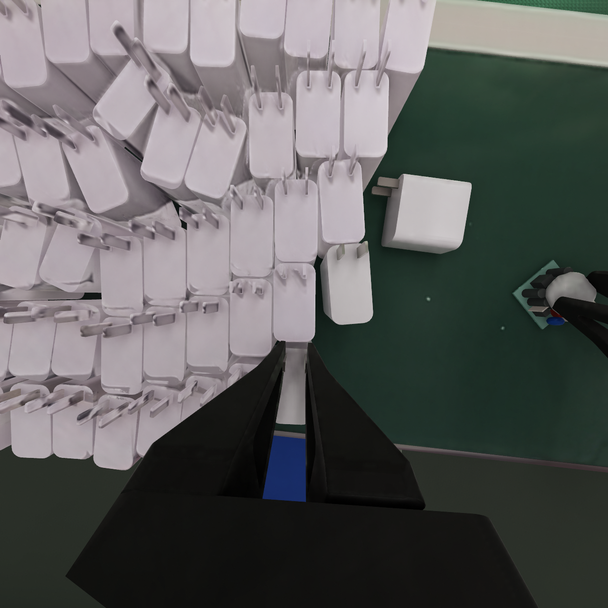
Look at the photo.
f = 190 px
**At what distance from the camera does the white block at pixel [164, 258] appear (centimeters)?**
11.9 centimeters.

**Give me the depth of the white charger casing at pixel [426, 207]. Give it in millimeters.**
140 millimeters.

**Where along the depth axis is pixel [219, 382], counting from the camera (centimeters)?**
12.3 centimeters.

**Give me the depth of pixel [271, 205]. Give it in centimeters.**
11.7 centimeters.

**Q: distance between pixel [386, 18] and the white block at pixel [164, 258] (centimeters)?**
19.9 centimeters.

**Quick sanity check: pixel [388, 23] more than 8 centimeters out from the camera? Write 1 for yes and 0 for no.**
1

